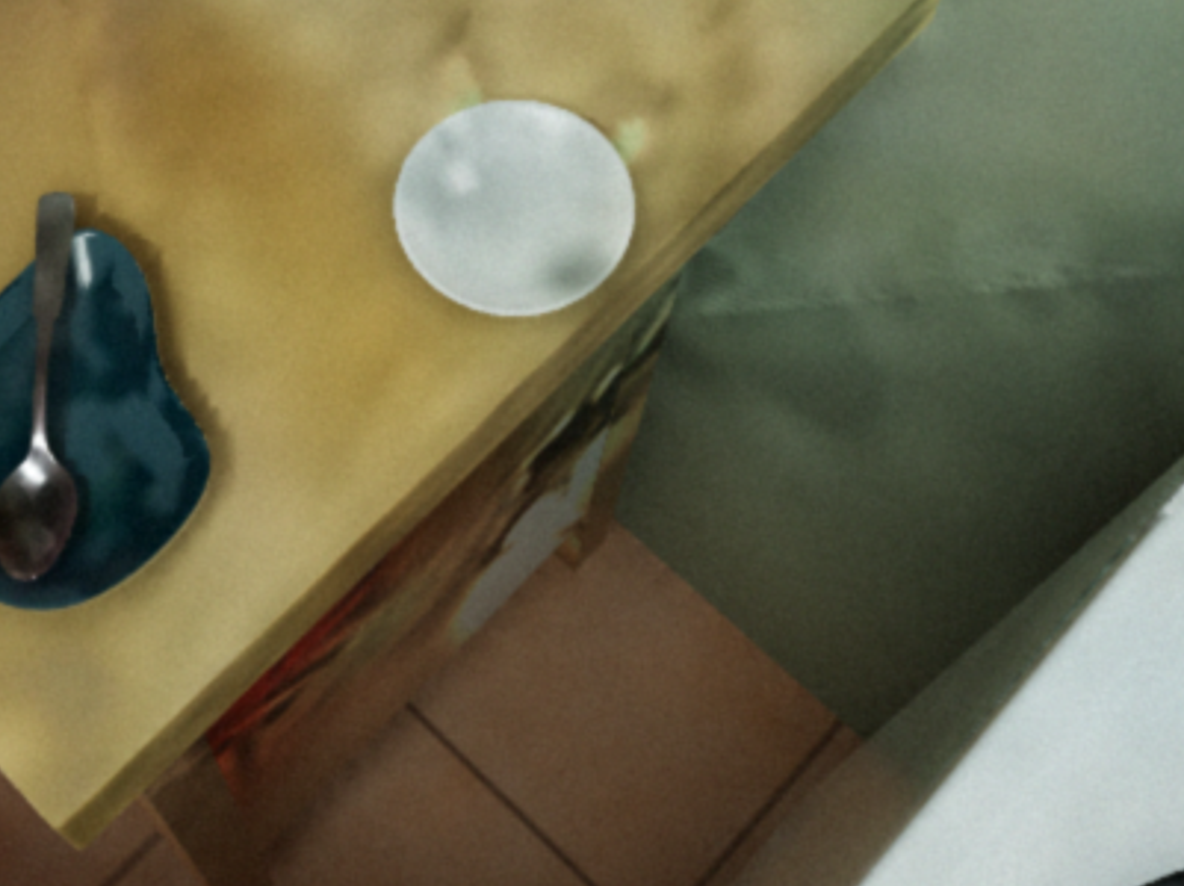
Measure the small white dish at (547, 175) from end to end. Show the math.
True span ≈ 9.5 cm
Edges: (396, 208), (634, 208)
Span in pixels = 634 - 396 = 238 px
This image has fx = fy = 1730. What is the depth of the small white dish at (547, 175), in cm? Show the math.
Distance = focal length * true span / span in pixels = 1730 * 9.5 / 238 = 69.1 cm
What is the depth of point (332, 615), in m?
1.00
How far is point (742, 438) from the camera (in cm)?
127.7
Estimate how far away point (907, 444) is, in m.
1.10
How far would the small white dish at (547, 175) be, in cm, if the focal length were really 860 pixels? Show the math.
Distance = focal length * true span / span in pixels = 860 * 9.5 / 238 = 34.3 cm
